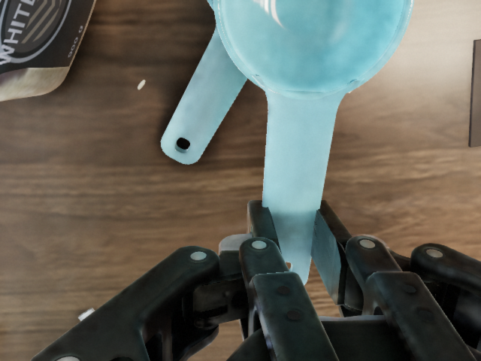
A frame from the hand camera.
From the end effector fingertips to the blue ladle at pixel column 197, row 111 it is 2.8in.
